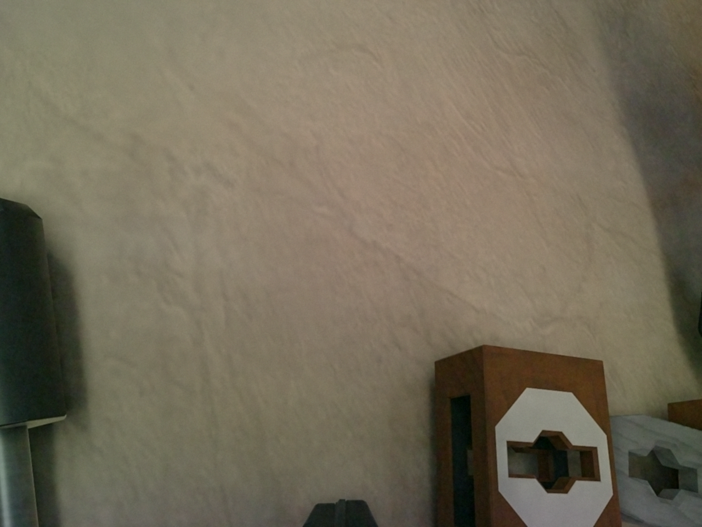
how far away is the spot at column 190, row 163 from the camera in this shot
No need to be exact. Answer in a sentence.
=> The camera is 5 in from the spot at column 190, row 163.
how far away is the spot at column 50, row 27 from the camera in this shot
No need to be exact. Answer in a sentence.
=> The camera is 5 in from the spot at column 50, row 27.
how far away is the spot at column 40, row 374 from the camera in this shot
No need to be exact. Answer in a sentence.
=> The camera is 3 in from the spot at column 40, row 374.
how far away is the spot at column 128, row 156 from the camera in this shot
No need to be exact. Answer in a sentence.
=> The camera is 5 in from the spot at column 128, row 156.
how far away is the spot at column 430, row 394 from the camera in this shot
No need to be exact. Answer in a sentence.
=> The camera is 5 in from the spot at column 430, row 394.
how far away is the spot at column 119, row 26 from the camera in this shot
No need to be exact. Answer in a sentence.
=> The camera is 5 in from the spot at column 119, row 26.
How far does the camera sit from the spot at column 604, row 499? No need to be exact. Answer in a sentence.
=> It's roughly 4 in from the lens.
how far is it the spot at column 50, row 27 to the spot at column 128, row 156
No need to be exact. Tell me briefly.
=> Approximately 1 in.
